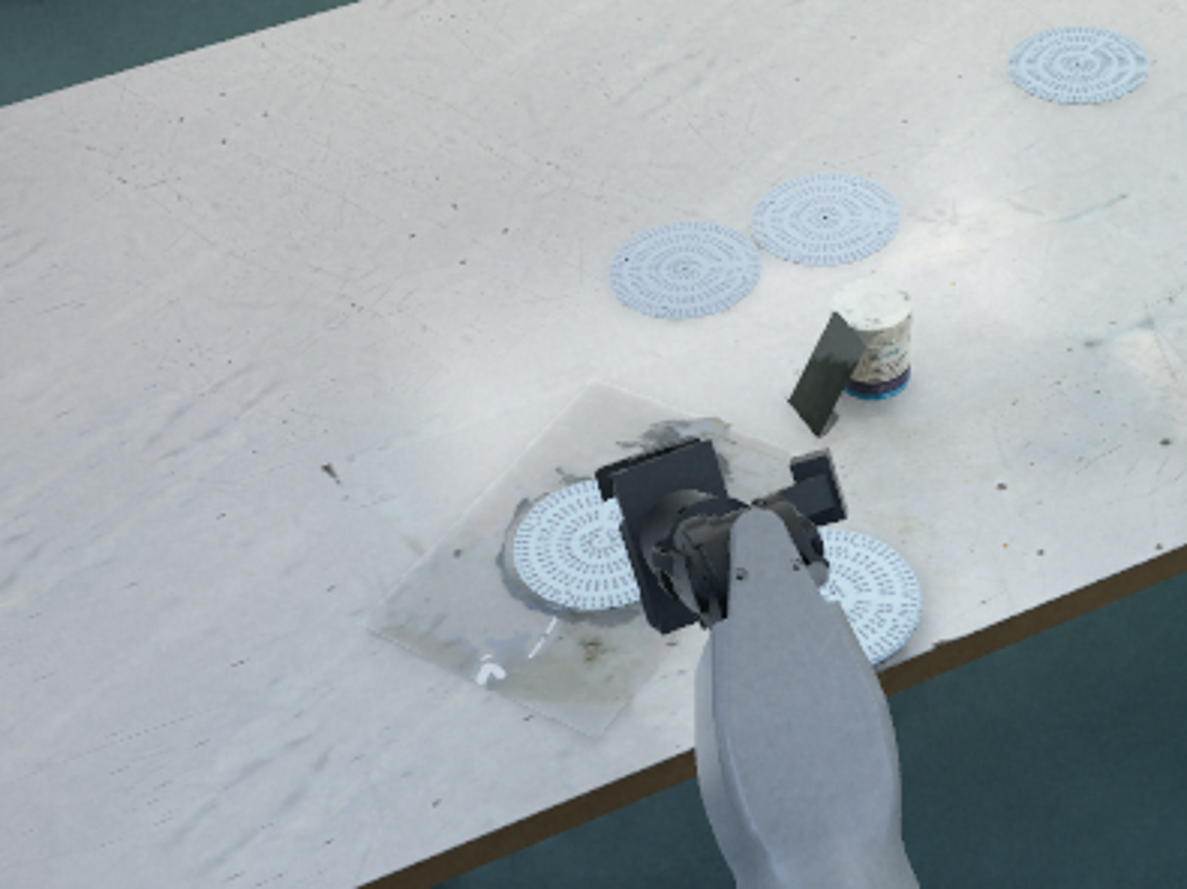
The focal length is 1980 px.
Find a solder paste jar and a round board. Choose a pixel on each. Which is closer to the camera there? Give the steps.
Solder paste jar: at (887, 322), depth ≈ 146.6 cm
Round board: at (860, 229), depth ≈ 167.0 cm
Comparison: 146.6 < 167.0
Closer: solder paste jar
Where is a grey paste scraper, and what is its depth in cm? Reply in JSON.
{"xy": [818, 406], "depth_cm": 148.7}
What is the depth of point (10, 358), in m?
1.642
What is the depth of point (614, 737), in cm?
129.9
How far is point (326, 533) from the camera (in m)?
1.461
